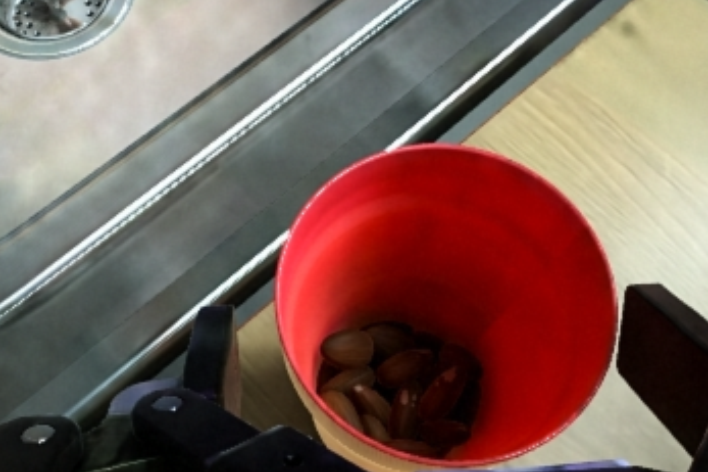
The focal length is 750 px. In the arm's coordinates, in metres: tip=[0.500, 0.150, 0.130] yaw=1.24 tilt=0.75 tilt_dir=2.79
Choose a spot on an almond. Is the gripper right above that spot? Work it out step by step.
Almond: pixel (354, 352)
Going straight down, the gripper lands at: (388, 384)
Offset right in the picture ≈ -0.011 m
Offset up in the picture ≈ 0.009 m
Picture right, in the arm's axes = (cos(yaw), sin(yaw)) = (cos(1.24), sin(1.24)) = (0.325, 0.946)
Picture up, in the arm's axes = (-sin(yaw), cos(yaw)) = (-0.946, 0.325)
Move = offset right × picture right + offset up × picture up = -0.011 × (0.325, 0.946) + 0.009 × (-0.946, 0.325) = (-0.012, -0.007) m
Target = tip + move = (0.500, 0.150) + (-0.012, -0.007) = (0.488, 0.143) m
Distance to move = √((-0.012)² + (-0.007)²) = 0.014 m
Lined up (within 0.02 m)? 0.014 < 0.02, so yes
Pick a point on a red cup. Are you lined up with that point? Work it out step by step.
Red cup: pixel (374, 236)
Going straight down, the gripper lands at: (388, 384)
Offset right in the picture ≈ -0.006 m
Offset up in the picture ≈ 0.030 m
Picture right, in the arm's axes = (cos(yaw), sin(yaw)) = (cos(1.24), sin(1.24)) = (0.325, 0.946)
Picture up, in the arm's axes = (-sin(yaw), cos(yaw)) = (-0.946, 0.325)
Move = offset right × picture right + offset up × picture up = -0.006 × (0.325, 0.946) + 0.030 × (-0.946, 0.325) = (-0.030, 0.004) m
Target = tip + move = (0.500, 0.150) + (-0.030, 0.004) = (0.470, 0.154) m
Distance to move = √((-0.030)² + 0.004²) = 0.030 m
Lined up (within 0.02 m)? 0.030 ≥ 0.02, so no
